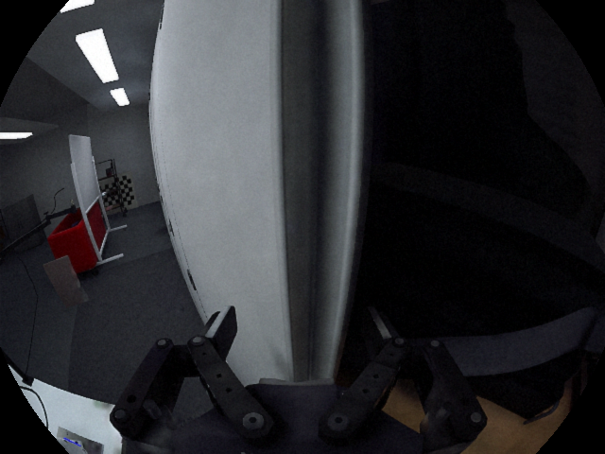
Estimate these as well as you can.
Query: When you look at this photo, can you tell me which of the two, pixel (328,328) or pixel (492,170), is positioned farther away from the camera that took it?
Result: Out of pixel (328,328) and pixel (492,170), the one further from the camera is pixel (492,170).
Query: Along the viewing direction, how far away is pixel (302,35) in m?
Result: In camera coordinates, pixel (302,35) has a depth of 0.060 meters.
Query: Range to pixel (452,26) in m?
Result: Pixel (452,26) sits 0.266 meters from the camera.
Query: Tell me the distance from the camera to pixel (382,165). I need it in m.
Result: In this image, the depth of pixel (382,165) is roughly 0.421 meters.
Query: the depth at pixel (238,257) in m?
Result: From the viewpoint of this photo, pixel (238,257) is 0.151 meters away.
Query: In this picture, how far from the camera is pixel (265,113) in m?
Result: The scene depth at pixel (265,113) is 0.077 meters.
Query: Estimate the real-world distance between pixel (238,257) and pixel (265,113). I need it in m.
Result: Measured point to point, pixel (238,257) and pixel (265,113) are 0.103 meters apart.
